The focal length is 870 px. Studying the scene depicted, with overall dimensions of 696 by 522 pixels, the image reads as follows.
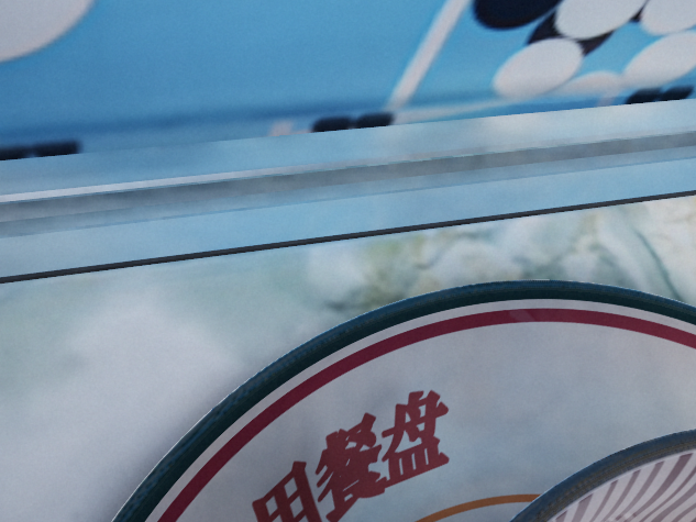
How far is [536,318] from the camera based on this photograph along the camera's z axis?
0.550 ft

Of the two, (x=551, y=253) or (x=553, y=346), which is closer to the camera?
(x=553, y=346)

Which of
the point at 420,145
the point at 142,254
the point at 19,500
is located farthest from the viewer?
the point at 420,145

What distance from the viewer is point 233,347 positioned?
0.175 metres

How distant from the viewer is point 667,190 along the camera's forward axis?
0.241 m

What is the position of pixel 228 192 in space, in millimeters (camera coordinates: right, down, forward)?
(-30, -17, 217)

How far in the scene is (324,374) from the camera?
15.3 centimetres

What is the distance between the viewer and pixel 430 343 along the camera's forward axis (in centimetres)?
16.1

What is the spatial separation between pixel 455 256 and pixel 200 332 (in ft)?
0.195

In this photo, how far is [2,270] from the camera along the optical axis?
18.8 cm

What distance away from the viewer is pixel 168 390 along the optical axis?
0.168 metres

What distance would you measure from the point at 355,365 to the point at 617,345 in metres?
0.054

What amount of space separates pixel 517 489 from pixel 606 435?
21 millimetres

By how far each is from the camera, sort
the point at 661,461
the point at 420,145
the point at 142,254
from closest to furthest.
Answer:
the point at 661,461
the point at 142,254
the point at 420,145

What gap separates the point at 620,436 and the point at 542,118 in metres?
0.100

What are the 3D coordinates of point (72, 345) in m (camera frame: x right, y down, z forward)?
(-0.053, 0.016, 0.167)

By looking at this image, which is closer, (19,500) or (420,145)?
(19,500)

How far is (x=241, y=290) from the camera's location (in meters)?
0.180

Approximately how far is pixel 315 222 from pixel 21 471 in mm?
88

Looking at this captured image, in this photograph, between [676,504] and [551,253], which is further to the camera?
[551,253]

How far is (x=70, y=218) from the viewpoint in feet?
0.675

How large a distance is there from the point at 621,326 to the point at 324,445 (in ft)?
0.209

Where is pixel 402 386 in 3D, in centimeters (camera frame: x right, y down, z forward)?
(1.0, 2.3, 16.0)
